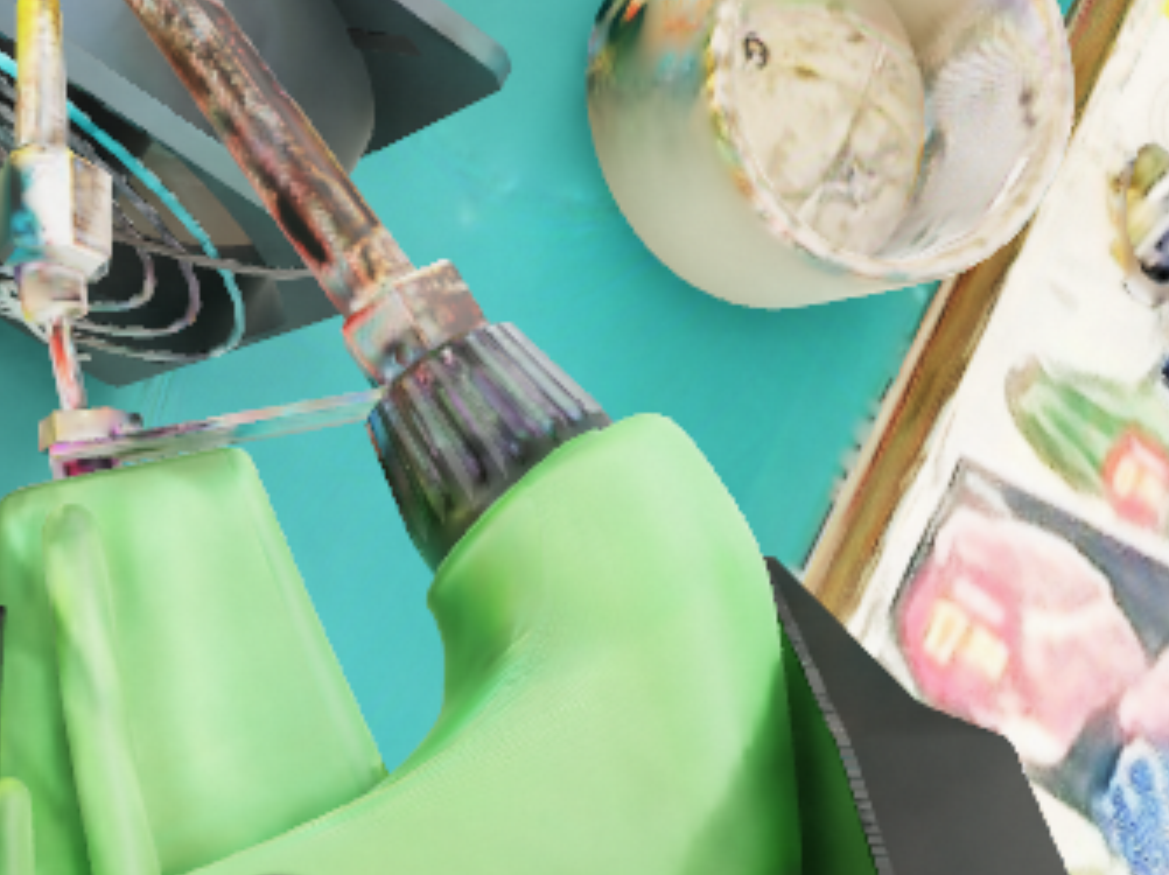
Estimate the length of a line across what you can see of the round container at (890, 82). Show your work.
Physical size ≈ 9.5 cm
Edge pixels: (602, 166), (1059, 13)
Size in pixels = √((1059 - 602)² + (166 - 13)²) = 482 px
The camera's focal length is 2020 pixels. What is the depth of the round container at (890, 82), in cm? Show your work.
Distance = focal length × physical size / size in pixels = 2020 × 9.5 / 482 = 39.8 cm
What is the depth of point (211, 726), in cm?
16.4
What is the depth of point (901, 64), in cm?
43.4
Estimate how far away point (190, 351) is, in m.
0.324
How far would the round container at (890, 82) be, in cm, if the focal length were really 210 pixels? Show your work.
Distance = focal length × physical size / size in pixels = 210 × 9.5 / 482 = 4.1 cm
